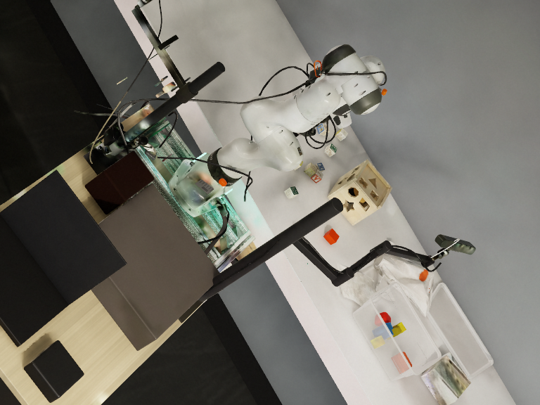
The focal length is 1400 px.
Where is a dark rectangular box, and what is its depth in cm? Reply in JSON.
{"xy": [128, 169], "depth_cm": 419.0}
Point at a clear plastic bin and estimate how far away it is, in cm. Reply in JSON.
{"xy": [365, 316], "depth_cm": 462.9}
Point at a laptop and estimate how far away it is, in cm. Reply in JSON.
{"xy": [58, 248], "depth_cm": 384.3}
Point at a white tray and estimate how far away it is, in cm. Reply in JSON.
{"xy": [449, 328], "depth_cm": 503.9}
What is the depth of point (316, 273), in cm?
464.8
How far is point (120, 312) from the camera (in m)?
3.978
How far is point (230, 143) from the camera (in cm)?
436.5
